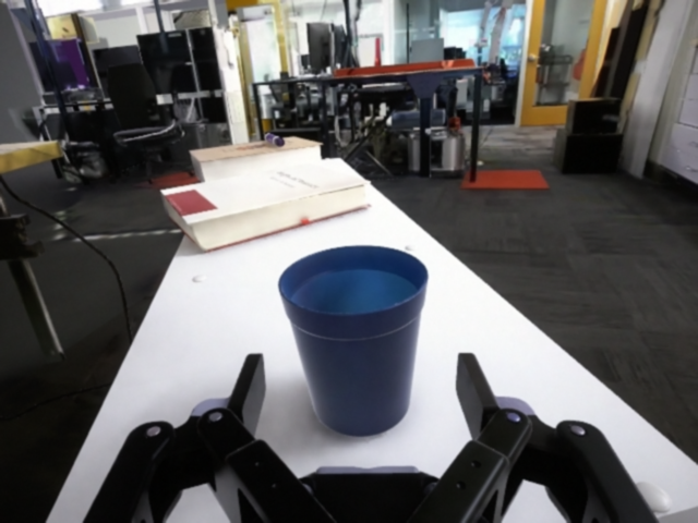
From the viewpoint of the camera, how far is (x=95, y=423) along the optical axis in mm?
237

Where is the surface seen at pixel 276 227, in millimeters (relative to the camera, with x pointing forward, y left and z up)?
(512, 92, 43)

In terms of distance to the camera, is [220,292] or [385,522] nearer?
[385,522]

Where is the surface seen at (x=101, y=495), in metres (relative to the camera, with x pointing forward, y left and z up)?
(0.108, 0.066, -0.062)

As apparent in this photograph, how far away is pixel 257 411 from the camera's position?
0.167 meters

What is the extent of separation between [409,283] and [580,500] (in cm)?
12.0

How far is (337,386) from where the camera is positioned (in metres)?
0.196

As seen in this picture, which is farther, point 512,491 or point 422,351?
point 422,351

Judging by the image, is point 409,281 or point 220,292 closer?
point 409,281

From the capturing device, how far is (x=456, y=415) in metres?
0.224

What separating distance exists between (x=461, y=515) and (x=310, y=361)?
0.110 metres

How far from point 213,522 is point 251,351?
0.407ft

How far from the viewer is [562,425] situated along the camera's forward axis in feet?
0.431

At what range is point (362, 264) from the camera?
240mm

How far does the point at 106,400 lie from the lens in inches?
10.01

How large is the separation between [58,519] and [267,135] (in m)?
0.810

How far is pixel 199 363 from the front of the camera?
28.2cm
